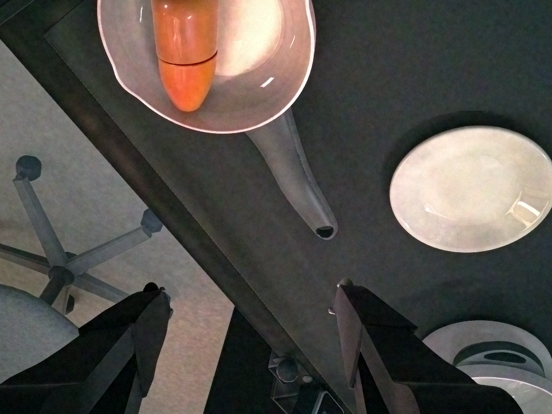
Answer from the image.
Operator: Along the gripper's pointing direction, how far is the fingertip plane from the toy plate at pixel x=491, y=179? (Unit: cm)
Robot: 17.4 cm.
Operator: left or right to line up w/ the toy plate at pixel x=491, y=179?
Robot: Right.
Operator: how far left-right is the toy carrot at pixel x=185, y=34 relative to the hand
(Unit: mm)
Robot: Left by 38 mm.
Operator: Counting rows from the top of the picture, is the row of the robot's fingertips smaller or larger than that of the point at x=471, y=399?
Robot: Smaller.
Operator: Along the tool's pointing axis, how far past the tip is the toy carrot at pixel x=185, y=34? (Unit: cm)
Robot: 14.5 cm.
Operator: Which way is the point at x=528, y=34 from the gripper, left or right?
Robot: Right.
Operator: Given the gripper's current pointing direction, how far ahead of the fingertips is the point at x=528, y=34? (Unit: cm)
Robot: 15.4 cm.
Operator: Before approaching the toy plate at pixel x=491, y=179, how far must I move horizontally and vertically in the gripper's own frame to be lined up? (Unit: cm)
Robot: Right by 14.2 cm / down by 3.2 cm.
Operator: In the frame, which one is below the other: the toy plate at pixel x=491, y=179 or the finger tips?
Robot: The finger tips.
